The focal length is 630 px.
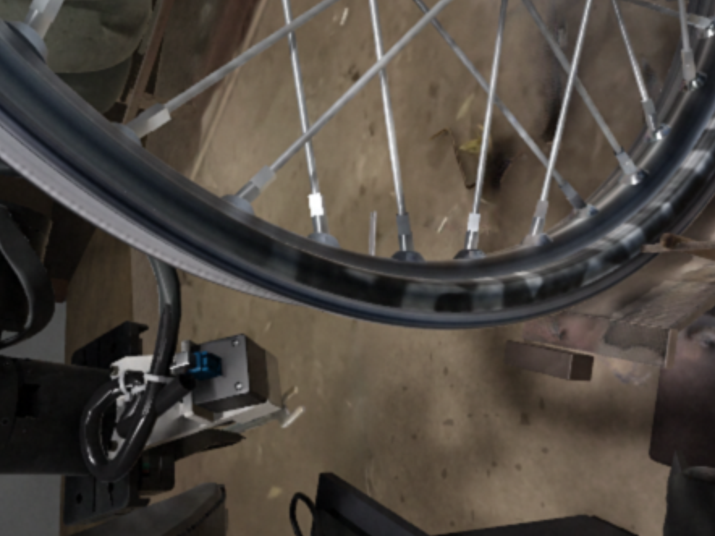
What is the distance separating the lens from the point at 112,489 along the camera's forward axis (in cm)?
32.3

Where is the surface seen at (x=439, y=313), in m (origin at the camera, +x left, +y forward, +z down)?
(-0.030, 0.232, 0.017)

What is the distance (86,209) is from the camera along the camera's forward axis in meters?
0.21

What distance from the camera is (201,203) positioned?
0.596 feet

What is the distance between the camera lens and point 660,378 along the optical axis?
1.847ft

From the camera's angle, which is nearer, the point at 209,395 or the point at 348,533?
the point at 209,395

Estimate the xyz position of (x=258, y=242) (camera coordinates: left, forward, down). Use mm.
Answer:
(31, 191, -8)

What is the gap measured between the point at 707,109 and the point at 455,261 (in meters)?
0.19

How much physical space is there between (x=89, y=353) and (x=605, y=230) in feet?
0.97

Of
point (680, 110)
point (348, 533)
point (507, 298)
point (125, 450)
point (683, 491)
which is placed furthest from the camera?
point (348, 533)

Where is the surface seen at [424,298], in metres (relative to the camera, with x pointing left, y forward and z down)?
(-0.024, 0.229, 0.011)

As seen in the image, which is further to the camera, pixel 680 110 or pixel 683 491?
pixel 680 110

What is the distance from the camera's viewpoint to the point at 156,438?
1.027 feet

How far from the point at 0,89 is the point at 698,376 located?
556mm

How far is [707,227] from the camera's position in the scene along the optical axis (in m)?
0.36

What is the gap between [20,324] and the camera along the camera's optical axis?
29.8 cm

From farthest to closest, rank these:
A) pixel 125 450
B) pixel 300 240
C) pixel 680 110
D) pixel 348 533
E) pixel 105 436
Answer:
pixel 348 533
pixel 680 110
pixel 105 436
pixel 125 450
pixel 300 240

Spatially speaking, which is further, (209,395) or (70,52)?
(70,52)

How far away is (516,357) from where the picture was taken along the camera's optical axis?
33.2 centimetres

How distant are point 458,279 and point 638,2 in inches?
8.42

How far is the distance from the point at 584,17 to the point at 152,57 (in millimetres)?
1081

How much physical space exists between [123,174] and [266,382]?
16.6 centimetres

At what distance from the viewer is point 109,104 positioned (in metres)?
1.27
